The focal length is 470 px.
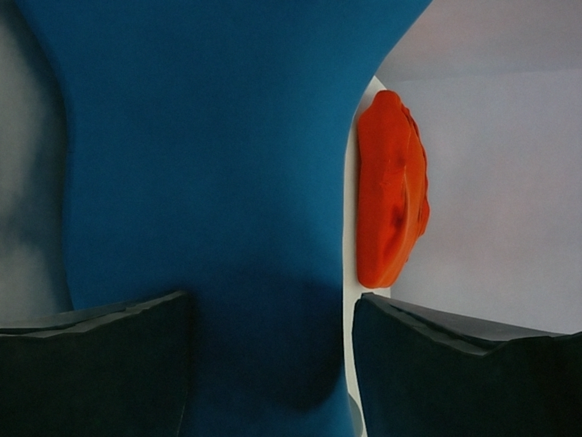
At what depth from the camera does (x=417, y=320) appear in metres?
0.07

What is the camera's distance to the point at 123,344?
0.213 ft

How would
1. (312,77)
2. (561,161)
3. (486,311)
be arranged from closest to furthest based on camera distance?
(312,77), (561,161), (486,311)

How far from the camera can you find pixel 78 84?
120mm

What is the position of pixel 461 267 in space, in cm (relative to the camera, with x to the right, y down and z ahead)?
(30.6, 8.7, 83.6)

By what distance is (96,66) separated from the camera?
116 millimetres

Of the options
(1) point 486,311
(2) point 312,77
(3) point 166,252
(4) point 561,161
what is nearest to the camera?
(2) point 312,77

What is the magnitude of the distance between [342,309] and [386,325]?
1.39 inches

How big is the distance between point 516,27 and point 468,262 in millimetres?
424

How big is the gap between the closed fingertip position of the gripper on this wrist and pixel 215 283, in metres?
0.01

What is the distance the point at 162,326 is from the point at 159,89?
0.06m

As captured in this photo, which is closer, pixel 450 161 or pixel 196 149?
pixel 196 149

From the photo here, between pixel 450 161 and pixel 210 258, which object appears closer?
pixel 210 258

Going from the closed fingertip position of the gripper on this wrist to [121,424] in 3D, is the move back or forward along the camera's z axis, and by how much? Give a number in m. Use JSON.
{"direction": "back", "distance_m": 0.046}

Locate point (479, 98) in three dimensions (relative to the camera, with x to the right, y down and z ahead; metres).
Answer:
(0.322, -0.204, 0.798)

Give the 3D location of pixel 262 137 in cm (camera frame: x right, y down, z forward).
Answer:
(-0.6, -1.6, 9.5)

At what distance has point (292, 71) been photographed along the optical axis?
0.09m

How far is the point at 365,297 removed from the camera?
0.318ft

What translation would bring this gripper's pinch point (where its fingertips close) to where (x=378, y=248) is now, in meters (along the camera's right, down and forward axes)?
(0.101, 0.018, 0.406)

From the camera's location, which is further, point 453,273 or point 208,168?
point 453,273

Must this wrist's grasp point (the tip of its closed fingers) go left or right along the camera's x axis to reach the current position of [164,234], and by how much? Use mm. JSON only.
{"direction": "left", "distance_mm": 26}

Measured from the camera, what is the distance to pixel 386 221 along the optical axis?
0.51m

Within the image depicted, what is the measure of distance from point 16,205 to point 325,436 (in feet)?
0.35

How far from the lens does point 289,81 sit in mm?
90

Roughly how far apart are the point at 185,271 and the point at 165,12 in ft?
0.19

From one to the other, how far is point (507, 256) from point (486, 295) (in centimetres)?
7.9

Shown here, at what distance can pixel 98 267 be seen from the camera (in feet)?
0.39
